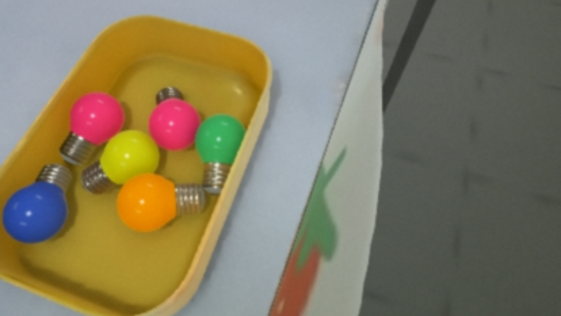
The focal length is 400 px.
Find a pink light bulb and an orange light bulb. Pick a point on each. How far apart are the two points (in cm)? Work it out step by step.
Pink light bulb: at (105, 113), depth ≈ 32.7 cm
Orange light bulb: at (149, 209), depth ≈ 28.3 cm
Offset in the image plane ≈ 8.5 cm
Depth offset = 32.7 − 28.3 = 4.4 cm
Distance = √(offset in the image plane² + depth offset²) = √(8.5² + 4.4²) = 9.6 cm
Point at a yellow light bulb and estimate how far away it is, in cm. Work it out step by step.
Position in the image: (118, 168)
Opposite edges: (81, 174), (155, 144)
Apparent size = √((155 − 81)² + (174 − 144)²) = 80 px
Physical size ≈ 6.2 cm
Distance from the camera = focal length × physical size / apparent size = 400 × 6.2 / 80 = 31.0 cm
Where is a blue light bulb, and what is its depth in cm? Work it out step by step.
Position in the image: (46, 210)
Opposite edges: (25, 187), (62, 228)
Apparent size = √((62 − 25)² + (228 − 187)²) = 55 px
Physical size ≈ 4.1 cm
Distance from the camera = focal length × physical size / apparent size = 400 × 4.1 / 55 = 29.8 cm
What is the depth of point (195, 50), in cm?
38.2
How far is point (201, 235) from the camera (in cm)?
31.1
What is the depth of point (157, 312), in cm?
23.8
